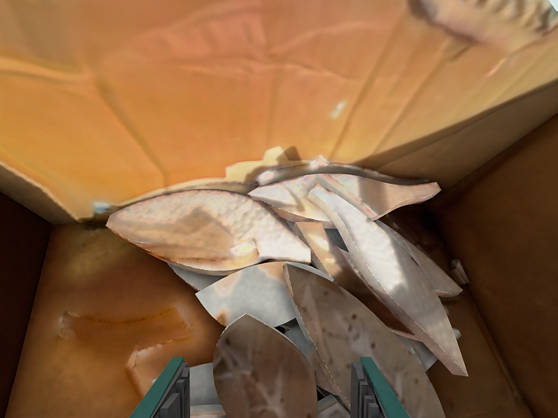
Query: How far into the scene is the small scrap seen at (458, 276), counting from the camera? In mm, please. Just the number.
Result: 178
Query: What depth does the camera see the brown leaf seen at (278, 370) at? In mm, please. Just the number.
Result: 111
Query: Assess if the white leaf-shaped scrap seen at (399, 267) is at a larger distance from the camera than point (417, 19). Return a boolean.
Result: True
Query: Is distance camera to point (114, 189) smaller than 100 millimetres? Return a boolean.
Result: False
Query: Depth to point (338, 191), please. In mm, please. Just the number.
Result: 167
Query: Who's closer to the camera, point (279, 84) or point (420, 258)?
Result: point (279, 84)
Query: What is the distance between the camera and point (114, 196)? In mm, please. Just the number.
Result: 156
